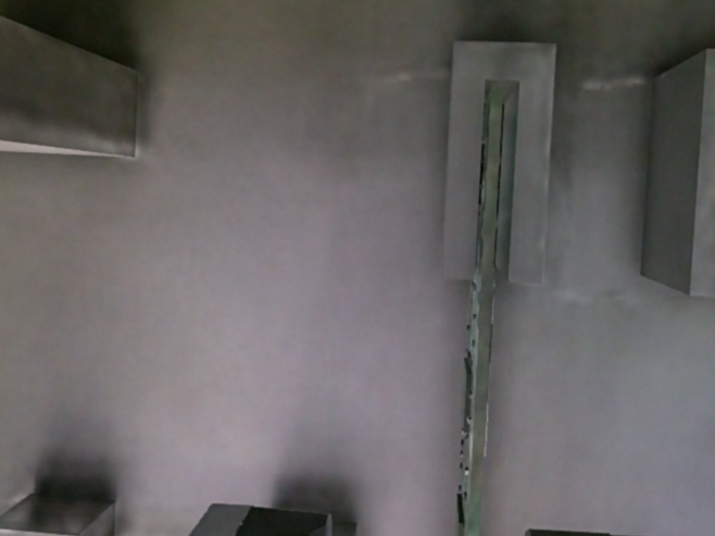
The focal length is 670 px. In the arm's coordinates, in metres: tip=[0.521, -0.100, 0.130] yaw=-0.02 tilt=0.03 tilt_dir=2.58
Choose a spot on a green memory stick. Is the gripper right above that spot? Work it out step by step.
Green memory stick: at (489, 147)
Going straight down, the gripper lands at: (432, 450)
Gap right in the image ≈ 0.005 m
Gap up in the image ≈ 0.055 m
Image right, in the arm's axes = (cos(yaw), sin(yaw)) = (cos(-0.02), sin(-0.02)) = (1.000, -0.020)
Image up, in the arm's axes = (-sin(yaw), cos(yaw)) = (0.020, 1.000)
Move = gap right * image right + gap up * image up = 0.005 * (1.000, -0.020) + 0.055 * (0.020, 1.000) = (0.006, 0.055) m
Target = tip + move = (0.521, -0.100) + (0.006, 0.055) = (0.527, -0.045) m
Distance to move = sqrt(0.006^2 + 0.055^2) = 0.055 m
Lined up (within 0.02 m)? 0.055 >= 0.02, so no
